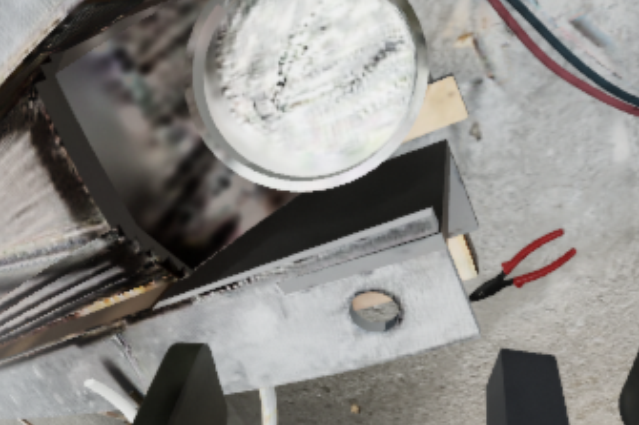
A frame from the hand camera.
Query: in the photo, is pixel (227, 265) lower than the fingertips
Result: no
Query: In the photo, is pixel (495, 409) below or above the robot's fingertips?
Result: below
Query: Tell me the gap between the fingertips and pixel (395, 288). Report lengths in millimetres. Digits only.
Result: 31
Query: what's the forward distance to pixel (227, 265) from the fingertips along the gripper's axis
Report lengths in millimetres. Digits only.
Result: 62
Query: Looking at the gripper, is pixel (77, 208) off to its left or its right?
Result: left
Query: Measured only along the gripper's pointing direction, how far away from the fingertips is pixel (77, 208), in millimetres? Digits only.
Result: 31
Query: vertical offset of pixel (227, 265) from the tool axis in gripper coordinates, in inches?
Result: 0.7 down
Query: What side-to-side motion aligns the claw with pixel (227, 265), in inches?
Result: 2.6 to the left
